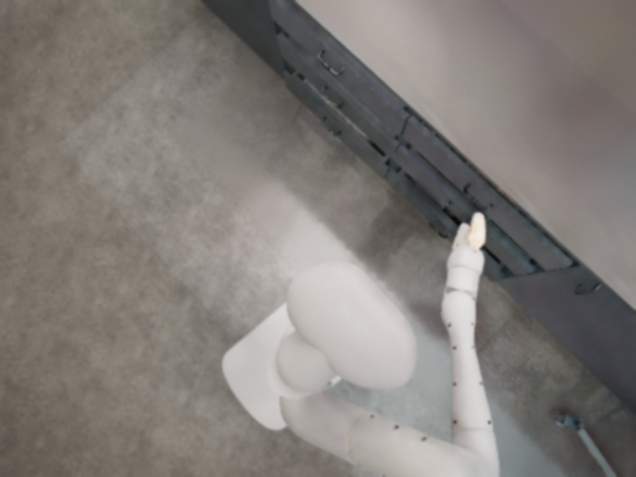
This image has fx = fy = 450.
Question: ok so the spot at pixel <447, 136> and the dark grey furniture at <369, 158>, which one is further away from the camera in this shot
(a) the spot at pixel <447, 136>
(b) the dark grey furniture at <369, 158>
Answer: (b)

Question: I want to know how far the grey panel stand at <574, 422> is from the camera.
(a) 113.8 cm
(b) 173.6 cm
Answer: (b)

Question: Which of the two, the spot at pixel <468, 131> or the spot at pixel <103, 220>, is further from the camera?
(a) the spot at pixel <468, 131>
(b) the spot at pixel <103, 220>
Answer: (b)

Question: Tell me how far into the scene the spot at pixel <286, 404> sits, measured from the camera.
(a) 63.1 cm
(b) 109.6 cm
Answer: (b)

